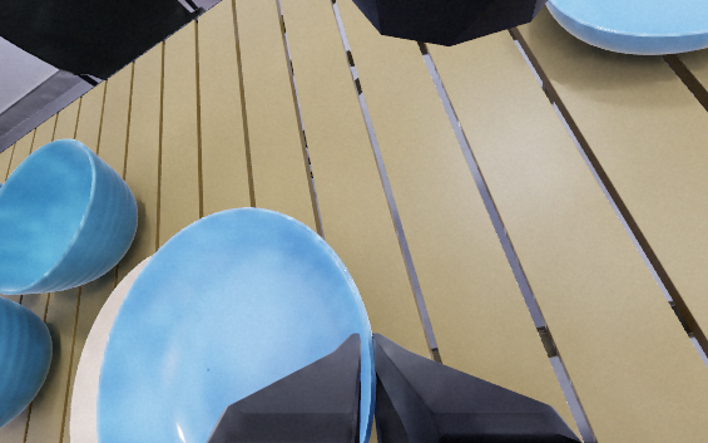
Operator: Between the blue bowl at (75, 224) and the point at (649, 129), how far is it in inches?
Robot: 18.7
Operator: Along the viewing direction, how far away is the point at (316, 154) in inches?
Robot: 9.9
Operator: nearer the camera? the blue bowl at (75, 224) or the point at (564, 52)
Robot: point at (564, 52)
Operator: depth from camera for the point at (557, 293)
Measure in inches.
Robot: 6.4
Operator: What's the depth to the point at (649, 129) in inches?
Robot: 6.6
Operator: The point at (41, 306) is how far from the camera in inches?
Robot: 13.3
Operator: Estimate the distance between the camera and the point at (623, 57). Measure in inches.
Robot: 7.3
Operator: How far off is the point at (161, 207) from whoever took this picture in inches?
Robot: 12.1
